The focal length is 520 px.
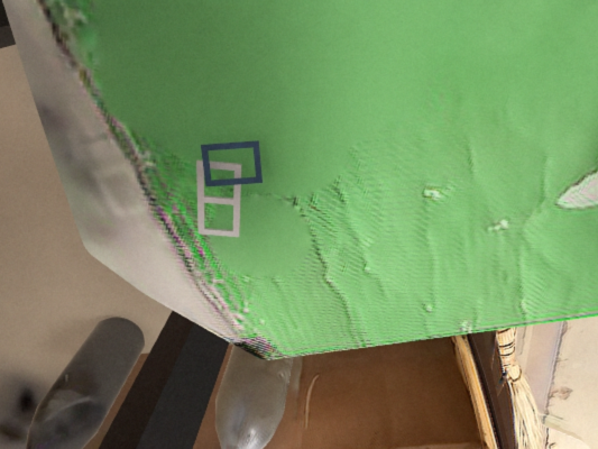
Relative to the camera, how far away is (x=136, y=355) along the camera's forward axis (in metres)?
0.83

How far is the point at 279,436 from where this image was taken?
67.1 cm

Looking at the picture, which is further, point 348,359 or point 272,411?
point 348,359

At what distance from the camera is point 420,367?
723 mm

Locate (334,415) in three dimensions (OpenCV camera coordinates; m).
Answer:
(0.047, 0.248, 0.680)

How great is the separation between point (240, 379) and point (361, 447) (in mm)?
167

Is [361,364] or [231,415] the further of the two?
[361,364]

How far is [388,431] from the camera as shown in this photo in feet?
2.10

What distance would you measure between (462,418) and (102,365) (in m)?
0.50

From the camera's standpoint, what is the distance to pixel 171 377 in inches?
15.55

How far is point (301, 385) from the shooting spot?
2.438ft

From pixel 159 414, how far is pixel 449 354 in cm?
48.1

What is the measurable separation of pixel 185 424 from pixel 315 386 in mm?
374

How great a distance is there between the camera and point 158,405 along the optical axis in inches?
14.61

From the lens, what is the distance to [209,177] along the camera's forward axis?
0.570 feet

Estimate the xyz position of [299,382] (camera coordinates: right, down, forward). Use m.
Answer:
(0.000, 0.226, 0.750)

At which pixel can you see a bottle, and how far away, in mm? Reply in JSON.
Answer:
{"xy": [90, 384], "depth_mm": 731}

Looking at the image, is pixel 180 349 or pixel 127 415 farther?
pixel 180 349
